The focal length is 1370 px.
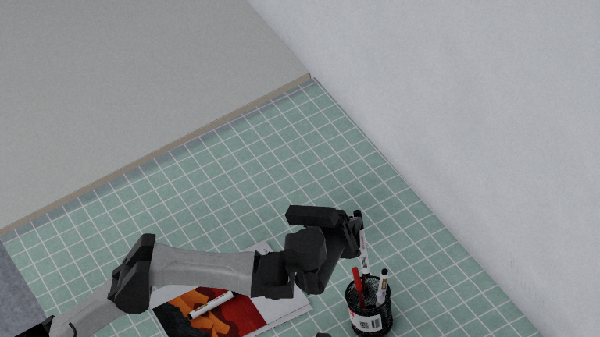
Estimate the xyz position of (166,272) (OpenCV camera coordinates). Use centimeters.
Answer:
(-23.5, 18.3, 239.3)

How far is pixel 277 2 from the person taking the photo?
3.243 metres

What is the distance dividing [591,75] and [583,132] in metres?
0.130

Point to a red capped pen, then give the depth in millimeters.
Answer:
(362,302), 2655 millimeters

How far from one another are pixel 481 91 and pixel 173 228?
861 mm

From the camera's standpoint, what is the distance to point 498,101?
2336 millimetres

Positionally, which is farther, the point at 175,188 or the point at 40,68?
the point at 40,68

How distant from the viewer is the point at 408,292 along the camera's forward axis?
2744mm

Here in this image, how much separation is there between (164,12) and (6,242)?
0.802m

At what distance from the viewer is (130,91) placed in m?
3.284

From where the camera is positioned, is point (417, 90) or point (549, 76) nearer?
point (549, 76)

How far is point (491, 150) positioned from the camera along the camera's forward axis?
2.455 m

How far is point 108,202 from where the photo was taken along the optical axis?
303.3cm

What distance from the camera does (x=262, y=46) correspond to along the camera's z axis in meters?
3.337

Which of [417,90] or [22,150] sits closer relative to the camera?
[417,90]

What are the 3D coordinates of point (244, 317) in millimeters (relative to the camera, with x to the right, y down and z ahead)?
(-112, 301, 2748)

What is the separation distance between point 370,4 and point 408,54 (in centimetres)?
14.1

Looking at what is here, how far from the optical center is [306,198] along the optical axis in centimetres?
296.1
